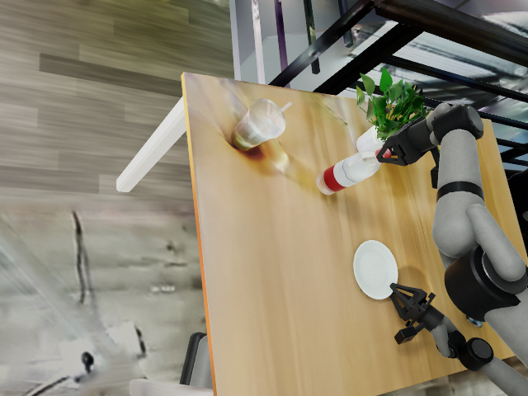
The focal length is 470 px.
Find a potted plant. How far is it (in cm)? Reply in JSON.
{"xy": [407, 106], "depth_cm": 120.2}
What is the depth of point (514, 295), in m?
0.560
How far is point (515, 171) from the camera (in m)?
2.302
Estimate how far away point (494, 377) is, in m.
1.087
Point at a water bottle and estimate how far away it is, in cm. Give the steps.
Pixel: (358, 164)
Edges: (342, 160), (354, 183)
Size in pixels = √((354 − 342)² + (183 − 160)²) = 26 px
Actual size ≈ 6.1 cm
Depth = focal length × actual size / size in pixels = 470 × 6.1 / 26 = 110.3 cm
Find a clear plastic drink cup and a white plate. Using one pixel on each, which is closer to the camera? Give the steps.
Clear plastic drink cup: at (255, 130), depth ≈ 101.0 cm
White plate: at (372, 275), depth ≈ 121.3 cm
Comparison: 101.0 < 121.3
Answer: clear plastic drink cup
